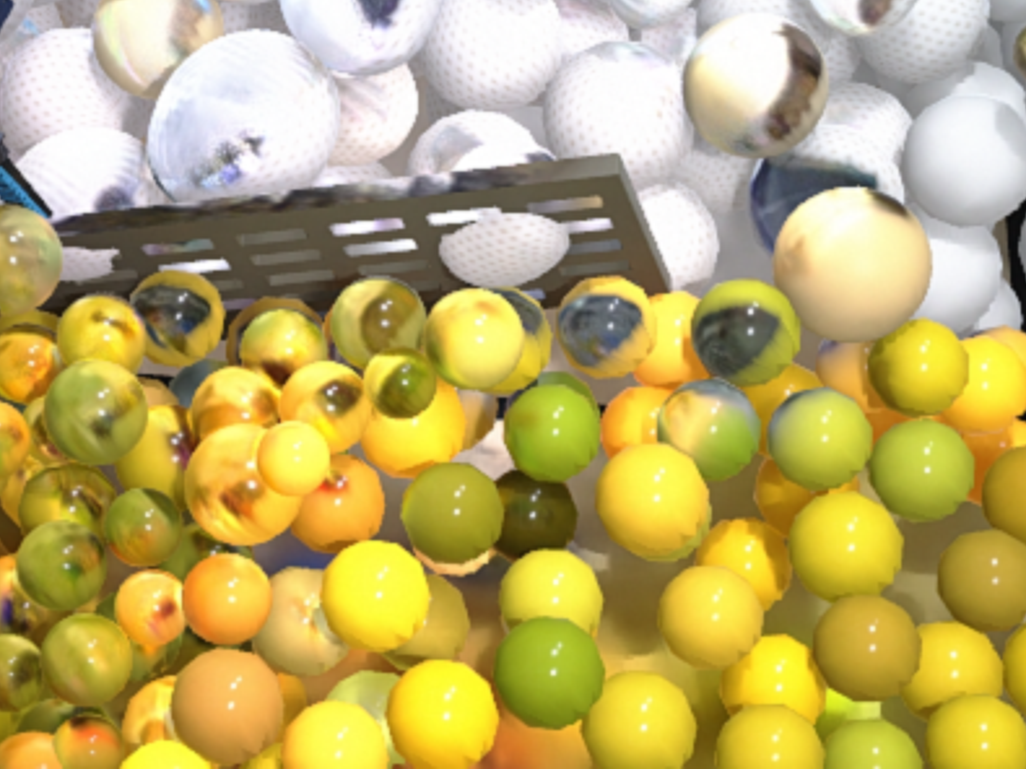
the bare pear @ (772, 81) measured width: 0.08 meters.
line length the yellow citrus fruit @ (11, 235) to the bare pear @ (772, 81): 0.43 meters.
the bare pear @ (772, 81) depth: 1.34 meters.
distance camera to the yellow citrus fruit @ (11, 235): 1.17 meters.
